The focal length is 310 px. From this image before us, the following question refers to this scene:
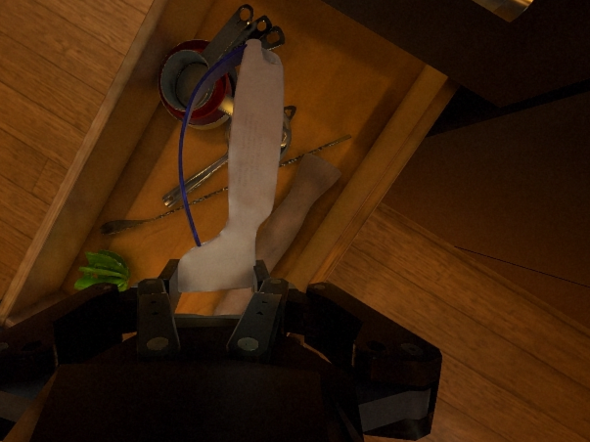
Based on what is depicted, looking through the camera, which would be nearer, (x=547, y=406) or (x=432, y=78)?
(x=432, y=78)

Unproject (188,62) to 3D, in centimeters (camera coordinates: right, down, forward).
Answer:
(-12.2, -17.0, 31.0)

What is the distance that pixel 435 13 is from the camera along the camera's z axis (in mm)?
211

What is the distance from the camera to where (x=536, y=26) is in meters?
0.193

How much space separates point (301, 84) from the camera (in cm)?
36.2

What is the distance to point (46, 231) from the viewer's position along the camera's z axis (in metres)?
0.254

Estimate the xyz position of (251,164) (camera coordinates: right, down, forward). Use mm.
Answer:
(-28, -30, 166)

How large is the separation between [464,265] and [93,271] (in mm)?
1061

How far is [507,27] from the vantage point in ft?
0.658

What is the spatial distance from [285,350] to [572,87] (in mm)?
240

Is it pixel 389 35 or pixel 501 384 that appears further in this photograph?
pixel 501 384

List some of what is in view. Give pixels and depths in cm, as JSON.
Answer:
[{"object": "rolling pin", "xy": [312, 167], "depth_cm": 33.3}, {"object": "measuring cup", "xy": [174, 79], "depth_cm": 31.5}]

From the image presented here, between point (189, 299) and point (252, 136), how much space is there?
277 mm

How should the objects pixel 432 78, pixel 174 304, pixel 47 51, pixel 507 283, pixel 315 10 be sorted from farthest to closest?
pixel 507 283 → pixel 47 51 → pixel 315 10 → pixel 432 78 → pixel 174 304

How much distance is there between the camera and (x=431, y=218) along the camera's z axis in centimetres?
77.3

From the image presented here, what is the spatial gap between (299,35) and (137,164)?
0.241m

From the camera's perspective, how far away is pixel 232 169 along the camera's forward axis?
16.3 centimetres

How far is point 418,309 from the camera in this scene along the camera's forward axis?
1.080m
